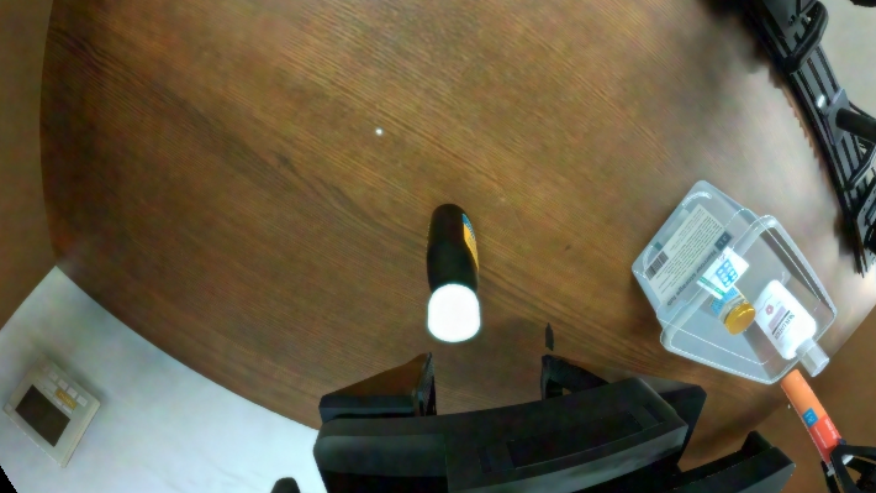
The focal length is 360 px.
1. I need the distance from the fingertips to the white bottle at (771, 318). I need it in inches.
17.2
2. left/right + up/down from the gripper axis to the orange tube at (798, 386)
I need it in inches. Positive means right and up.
[14.2, -5.5]
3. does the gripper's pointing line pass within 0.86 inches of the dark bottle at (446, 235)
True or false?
false
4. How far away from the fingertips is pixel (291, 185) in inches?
8.7
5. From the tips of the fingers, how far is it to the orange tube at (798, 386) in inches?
15.5
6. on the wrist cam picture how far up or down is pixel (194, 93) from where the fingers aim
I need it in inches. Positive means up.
5.7
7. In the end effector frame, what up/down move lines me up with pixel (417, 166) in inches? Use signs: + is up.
3.0
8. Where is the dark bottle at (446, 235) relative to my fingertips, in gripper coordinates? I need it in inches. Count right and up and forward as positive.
[-0.8, 1.3, 4.1]
